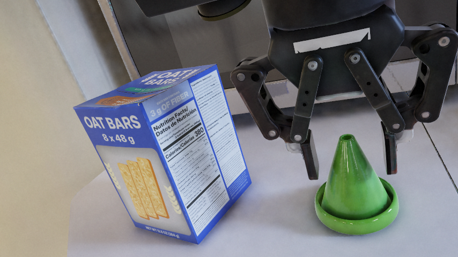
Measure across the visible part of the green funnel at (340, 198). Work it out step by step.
Physical size ~ 6.1 cm
Endpoints: (317, 216), (375, 172)
Size in pixels = sqrt((375 - 317)**2 + (216 - 172)**2) = 73 px
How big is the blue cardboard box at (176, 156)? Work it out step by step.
Physical size ~ 16.3 cm
Endpoints: (141, 77), (209, 231)
Size in pixels = sqrt((209 - 141)**2 + (231 - 77)**2) = 168 px
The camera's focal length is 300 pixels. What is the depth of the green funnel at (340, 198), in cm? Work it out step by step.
Depth = focal length * physical size / size in pixels = 300 * 6.1 / 73 = 25.1 cm
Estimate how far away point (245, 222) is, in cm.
28.0
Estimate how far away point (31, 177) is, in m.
0.559
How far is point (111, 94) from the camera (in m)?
0.277
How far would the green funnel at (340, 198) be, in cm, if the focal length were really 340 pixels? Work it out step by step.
Depth = focal length * physical size / size in pixels = 340 * 6.1 / 73 = 28.4 cm
